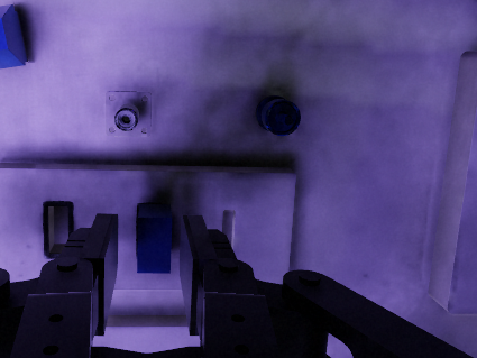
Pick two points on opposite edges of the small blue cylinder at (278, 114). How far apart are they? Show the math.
True span ≈ 1.3 cm
Edge pixels: (270, 131), (286, 99)
Apparent span = √((286 − 270)² + (131 − 99)²) = 36 px
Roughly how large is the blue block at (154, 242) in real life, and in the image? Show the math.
True span ≈ 2.5 cm
Edge pixels: (154, 204), (154, 273)
Apparent span = 273 − 204 = 69 px
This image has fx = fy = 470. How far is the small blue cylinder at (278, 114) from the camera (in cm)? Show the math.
Depth = focal length × true span ÷ apparent span = 470 × 1.3 ÷ 36 = 17.0 cm
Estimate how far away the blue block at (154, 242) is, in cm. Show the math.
Depth = focal length × true span ÷ apparent span = 470 × 2.5 ÷ 69 = 17.0 cm
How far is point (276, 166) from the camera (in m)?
0.190
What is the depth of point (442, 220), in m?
0.195
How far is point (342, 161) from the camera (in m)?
0.191
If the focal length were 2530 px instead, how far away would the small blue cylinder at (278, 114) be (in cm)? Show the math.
Depth = focal length × true span ÷ apparent span = 2530 × 1.3 ÷ 36 = 91.4 cm
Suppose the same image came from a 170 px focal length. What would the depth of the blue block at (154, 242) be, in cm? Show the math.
Depth = focal length × true span ÷ apparent span = 170 × 2.5 ÷ 69 = 6.2 cm
